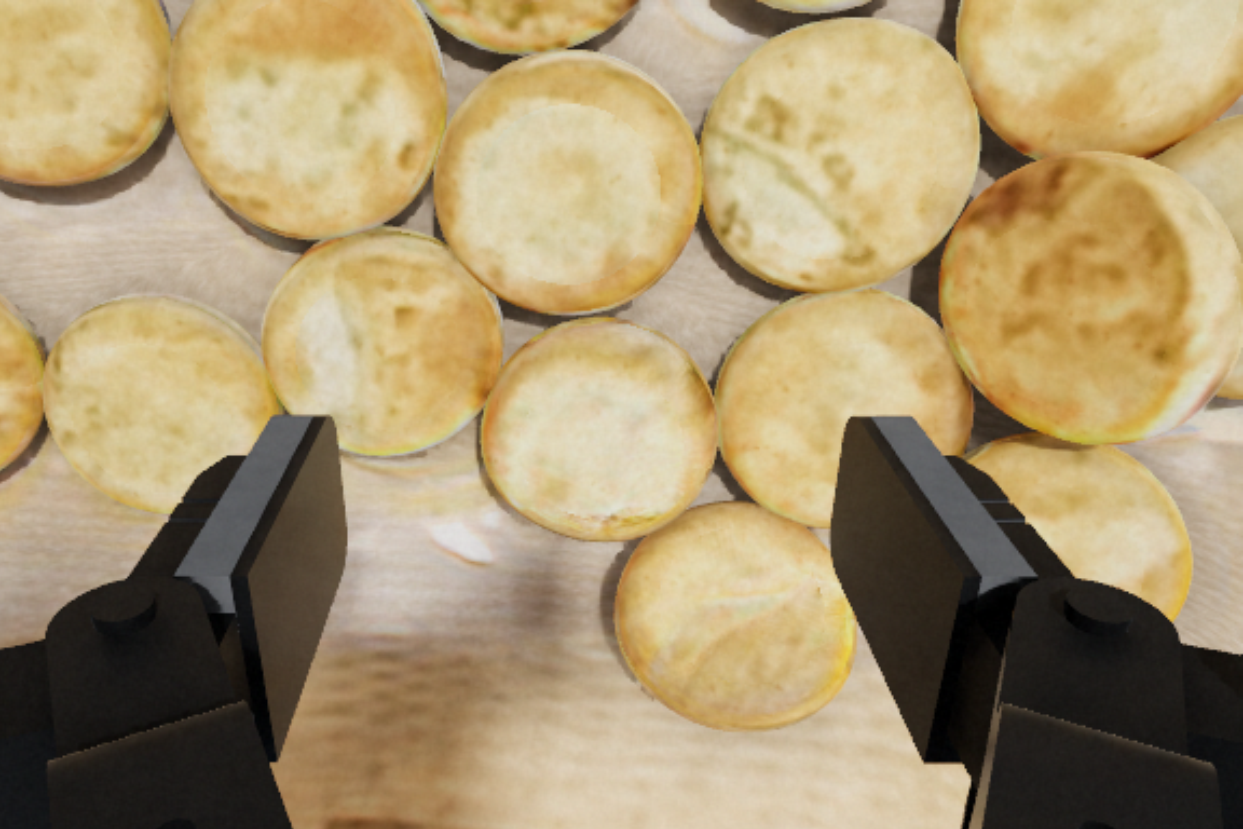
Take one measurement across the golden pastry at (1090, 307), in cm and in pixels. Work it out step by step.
True span ≈ 9.8 cm
Opposite edges: (1090, 151), (1090, 444)
Span in the image = 444 − 151 = 293 px
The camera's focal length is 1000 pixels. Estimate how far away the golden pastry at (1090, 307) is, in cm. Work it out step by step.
Distance = focal length × true span ÷ span in the image = 1000 × 9.8 ÷ 293 = 33.4 cm
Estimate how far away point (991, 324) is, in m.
0.35
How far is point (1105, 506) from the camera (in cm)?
36.3
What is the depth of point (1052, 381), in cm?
34.3
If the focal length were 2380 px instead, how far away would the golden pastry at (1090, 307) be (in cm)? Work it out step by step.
Distance = focal length × true span ÷ span in the image = 2380 × 9.8 ÷ 293 = 79.6 cm
